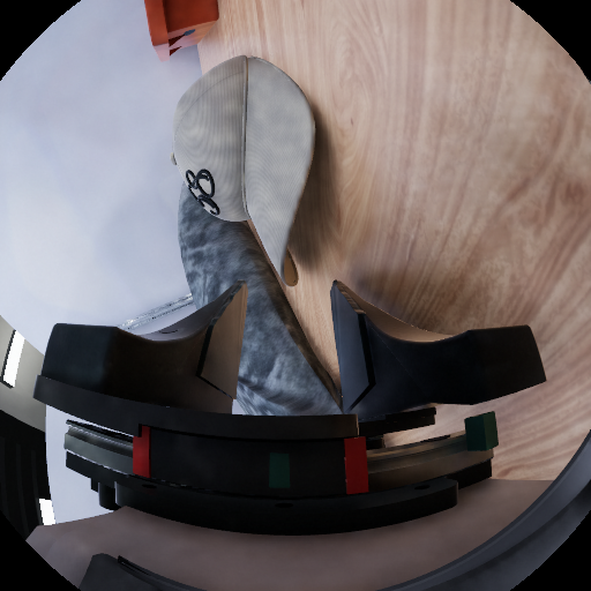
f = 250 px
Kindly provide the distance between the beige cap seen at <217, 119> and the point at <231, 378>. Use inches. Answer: 7 inches
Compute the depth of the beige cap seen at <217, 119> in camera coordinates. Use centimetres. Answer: 14 centimetres
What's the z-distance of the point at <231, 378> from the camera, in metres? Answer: 0.11 metres
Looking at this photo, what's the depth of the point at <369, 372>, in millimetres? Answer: 83 millimetres
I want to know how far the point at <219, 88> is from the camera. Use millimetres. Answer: 133 millimetres
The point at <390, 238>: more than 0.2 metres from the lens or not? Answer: No
